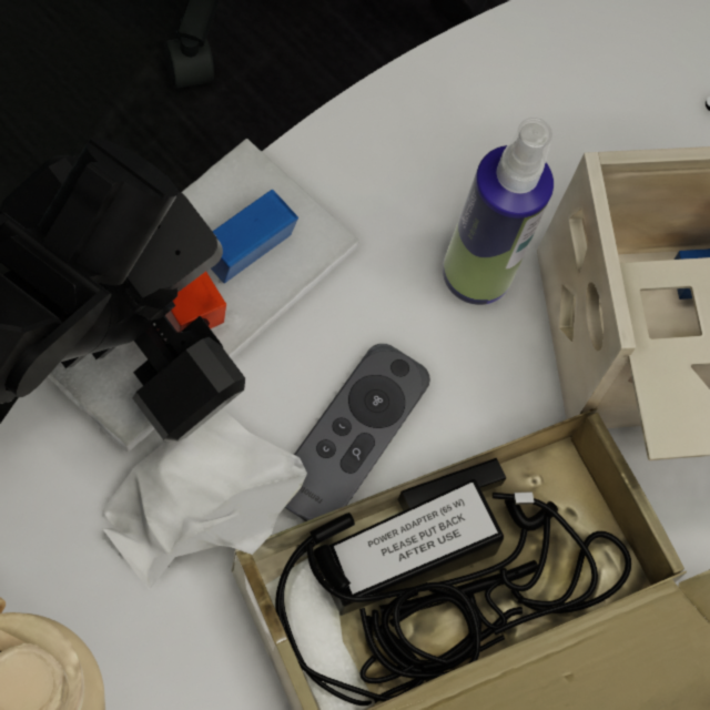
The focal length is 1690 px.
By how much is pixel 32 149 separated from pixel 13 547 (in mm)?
1080

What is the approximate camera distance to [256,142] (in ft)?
6.978

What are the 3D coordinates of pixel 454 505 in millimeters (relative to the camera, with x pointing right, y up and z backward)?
(64, -98, -1095)

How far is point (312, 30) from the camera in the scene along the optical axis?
2.205m

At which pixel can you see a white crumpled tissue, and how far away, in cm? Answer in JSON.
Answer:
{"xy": [231, 479], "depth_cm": 111.6}

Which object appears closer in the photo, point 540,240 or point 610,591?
point 610,591

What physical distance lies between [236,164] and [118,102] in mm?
959

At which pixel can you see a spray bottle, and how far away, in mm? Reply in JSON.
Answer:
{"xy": [495, 221], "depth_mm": 1089}

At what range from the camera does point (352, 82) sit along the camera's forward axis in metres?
2.180

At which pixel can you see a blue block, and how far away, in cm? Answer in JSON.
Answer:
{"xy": [260, 230], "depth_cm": 115.2}

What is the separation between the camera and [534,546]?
1.130 metres

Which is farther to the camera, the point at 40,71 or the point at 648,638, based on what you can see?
the point at 40,71

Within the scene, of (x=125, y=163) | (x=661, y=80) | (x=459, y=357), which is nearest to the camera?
(x=125, y=163)

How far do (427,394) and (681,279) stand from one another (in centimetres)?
19.8

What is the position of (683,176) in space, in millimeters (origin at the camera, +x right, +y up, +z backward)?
(219, 118, -1121)

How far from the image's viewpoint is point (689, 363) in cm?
105.3

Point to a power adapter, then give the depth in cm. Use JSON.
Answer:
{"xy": [393, 559], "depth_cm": 108.0}

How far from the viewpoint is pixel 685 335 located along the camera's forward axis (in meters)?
1.202

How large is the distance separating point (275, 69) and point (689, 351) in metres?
1.217

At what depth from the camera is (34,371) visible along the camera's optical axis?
0.883 m

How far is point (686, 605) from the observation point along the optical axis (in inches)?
42.16
